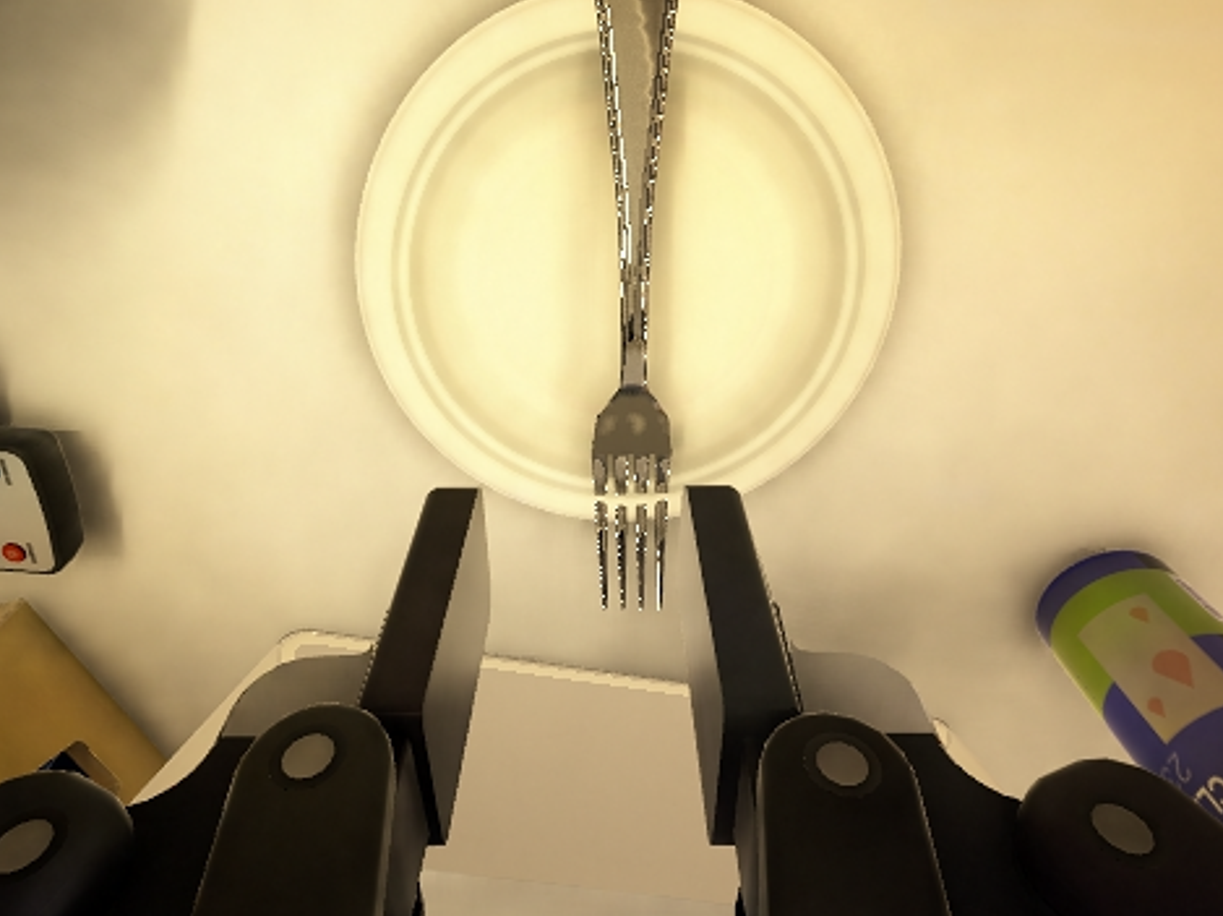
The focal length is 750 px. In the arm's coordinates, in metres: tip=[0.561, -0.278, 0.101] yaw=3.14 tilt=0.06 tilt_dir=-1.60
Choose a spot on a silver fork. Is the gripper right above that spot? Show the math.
Silver fork: pixel (648, 19)
Spot straight below the gripper: (593, 280)
Gap right in the image ≈ 0.014 m
Gap up in the image ≈ 0.067 m
Image right, in the arm's axes = (cos(yaw), sin(yaw)) = (cos(3.14), sin(3.14)) = (-1.000, 0.002)
Image up, in the arm's axes = (-sin(yaw), cos(yaw)) = (-0.002, -1.000)
Move = gap right · image right + gap up · image up = 0.014 · (-1.000, 0.002) + 0.067 · (-0.002, -1.000) = (-0.014, -0.067) m
Goal = tip + move = (0.561, -0.278) + (-0.014, -0.067) = (0.547, -0.345) m
Distance to move = √((-0.014)² + (-0.067)²) = 0.068 m
Lined up (within 0.02 m)? 0.068 ≥ 0.02, so no
